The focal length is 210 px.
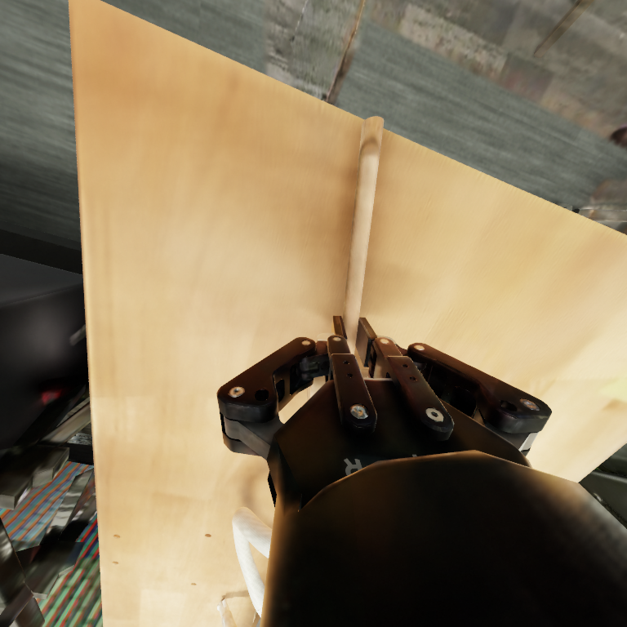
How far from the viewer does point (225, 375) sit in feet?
0.70

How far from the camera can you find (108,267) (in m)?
0.17

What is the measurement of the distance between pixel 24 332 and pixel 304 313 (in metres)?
0.38

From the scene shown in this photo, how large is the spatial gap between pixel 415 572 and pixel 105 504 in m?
0.45

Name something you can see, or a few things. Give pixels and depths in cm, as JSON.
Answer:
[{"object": "white rope", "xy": [246, 518], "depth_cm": 21.9}, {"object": "wooden mallet", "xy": [372, 160], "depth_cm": 12.4}]

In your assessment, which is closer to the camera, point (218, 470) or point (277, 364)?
point (277, 364)

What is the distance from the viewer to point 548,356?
210 mm

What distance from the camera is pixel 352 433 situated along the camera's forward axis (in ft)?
0.23

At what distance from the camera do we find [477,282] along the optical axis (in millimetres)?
181

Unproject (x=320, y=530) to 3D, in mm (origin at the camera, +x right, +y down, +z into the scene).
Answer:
(1, 38, 37)

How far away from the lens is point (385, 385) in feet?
0.31

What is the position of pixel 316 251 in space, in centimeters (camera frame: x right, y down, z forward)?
(0.2, -4.9, 17.0)

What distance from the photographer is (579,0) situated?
0.55 metres

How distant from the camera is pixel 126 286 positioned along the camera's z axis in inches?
7.01

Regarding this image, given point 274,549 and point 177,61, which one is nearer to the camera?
point 274,549

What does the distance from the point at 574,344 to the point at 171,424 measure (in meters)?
0.42

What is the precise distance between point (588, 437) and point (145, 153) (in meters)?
0.52
